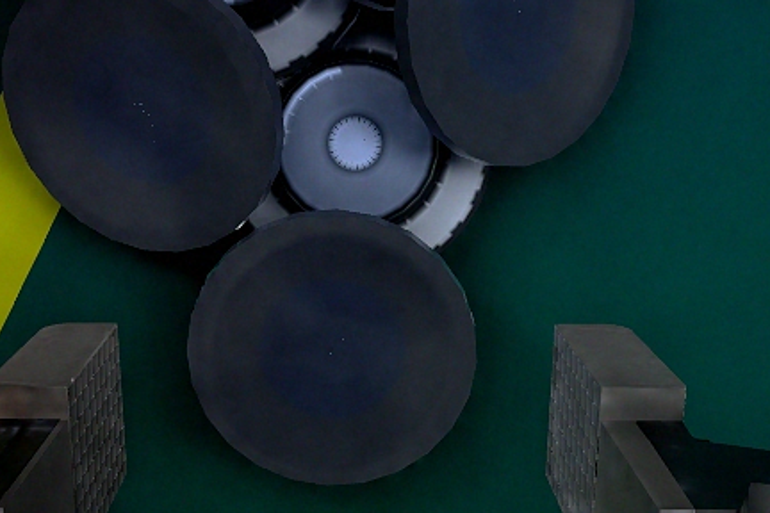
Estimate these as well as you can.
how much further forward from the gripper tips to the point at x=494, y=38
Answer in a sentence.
For the fingertips to be even with the point at x=494, y=38, the arm must advance 3.5 cm.

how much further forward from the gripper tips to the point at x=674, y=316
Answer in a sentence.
For the fingertips to be even with the point at x=674, y=316, the arm must advance 4.3 cm.

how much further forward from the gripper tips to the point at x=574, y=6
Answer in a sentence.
For the fingertips to be even with the point at x=574, y=6, the arm must advance 4.2 cm.

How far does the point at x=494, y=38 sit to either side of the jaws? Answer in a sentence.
The lateral offset of the point at x=494, y=38 from the gripper fingertips is 2.1 cm to the right.

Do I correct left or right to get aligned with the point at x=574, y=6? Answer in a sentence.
From the hand's current position, the point at x=574, y=6 is to the right.

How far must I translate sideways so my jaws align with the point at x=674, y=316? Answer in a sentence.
Laterally, the point at x=674, y=316 lies away from the gripper tips by 5.2 cm to the right.

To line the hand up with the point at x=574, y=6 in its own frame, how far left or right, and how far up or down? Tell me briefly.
You'd move 3.3 cm to the right and 4.3 cm up.

